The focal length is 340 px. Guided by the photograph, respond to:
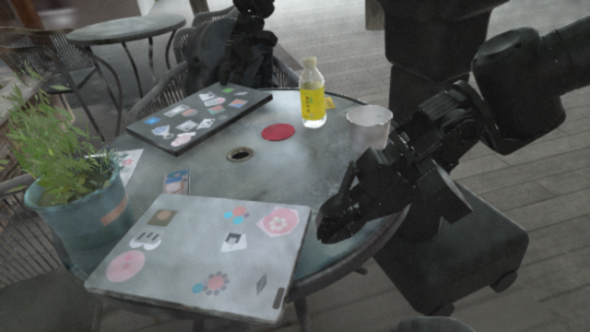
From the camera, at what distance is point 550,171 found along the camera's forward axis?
1788mm

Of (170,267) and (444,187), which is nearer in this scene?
(444,187)

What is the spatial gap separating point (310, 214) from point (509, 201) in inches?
57.64

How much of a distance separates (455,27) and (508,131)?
0.381 meters

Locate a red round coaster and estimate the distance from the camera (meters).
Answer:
(278, 129), 0.869 meters

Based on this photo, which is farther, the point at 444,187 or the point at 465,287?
the point at 465,287

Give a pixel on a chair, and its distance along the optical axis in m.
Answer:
(55, 305), 0.854 m

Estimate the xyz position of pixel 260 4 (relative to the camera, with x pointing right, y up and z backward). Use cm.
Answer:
(-11.5, 54.0, -112.6)

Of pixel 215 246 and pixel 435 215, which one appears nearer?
pixel 215 246

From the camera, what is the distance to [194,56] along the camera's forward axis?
1.203m

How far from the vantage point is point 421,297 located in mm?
1069

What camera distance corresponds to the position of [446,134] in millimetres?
399

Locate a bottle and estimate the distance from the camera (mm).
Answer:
(308,101), 812 mm

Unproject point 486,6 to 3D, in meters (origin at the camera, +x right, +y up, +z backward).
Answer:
(0.382, 0.318, -0.674)

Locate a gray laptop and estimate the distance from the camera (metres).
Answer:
[188, 271], 0.497 metres

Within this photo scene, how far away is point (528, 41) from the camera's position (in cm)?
37.3

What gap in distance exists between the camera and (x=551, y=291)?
4.003 ft

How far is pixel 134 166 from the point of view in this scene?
795 millimetres

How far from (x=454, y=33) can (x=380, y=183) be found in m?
0.476

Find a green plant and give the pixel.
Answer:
(76,209)

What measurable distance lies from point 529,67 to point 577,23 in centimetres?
6.4

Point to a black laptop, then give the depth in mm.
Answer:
[190,124], 887 mm

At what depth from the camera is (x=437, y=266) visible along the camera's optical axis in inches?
41.46
